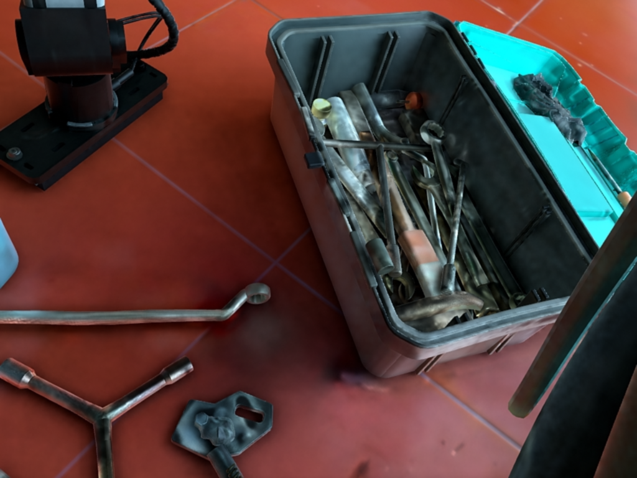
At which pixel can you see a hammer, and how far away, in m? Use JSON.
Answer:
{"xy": [415, 246], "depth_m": 0.577}

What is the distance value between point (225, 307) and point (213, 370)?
0.183 feet

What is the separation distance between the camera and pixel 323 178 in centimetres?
52.1

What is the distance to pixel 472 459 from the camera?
0.51m

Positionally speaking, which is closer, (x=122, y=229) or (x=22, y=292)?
(x=22, y=292)

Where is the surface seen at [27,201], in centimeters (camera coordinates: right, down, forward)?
(-28.5, -3.6, 57.1)

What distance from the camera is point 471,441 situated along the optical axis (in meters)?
0.52

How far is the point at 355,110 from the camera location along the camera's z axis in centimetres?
69.8

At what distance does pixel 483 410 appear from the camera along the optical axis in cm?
54.2

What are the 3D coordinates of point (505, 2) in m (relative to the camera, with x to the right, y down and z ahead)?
(0.307, -0.389, 0.958)

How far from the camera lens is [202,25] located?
773 mm

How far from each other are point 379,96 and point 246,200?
22.9cm

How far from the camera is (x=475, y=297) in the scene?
1.815 ft

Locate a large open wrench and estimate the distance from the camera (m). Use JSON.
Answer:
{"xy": [425, 184], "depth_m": 0.641}

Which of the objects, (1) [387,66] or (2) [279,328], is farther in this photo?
(1) [387,66]

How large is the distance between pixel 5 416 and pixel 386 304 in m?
0.31

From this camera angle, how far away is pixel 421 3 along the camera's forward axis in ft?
2.97

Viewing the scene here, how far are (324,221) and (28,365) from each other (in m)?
0.29

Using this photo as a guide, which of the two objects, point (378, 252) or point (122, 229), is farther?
point (122, 229)
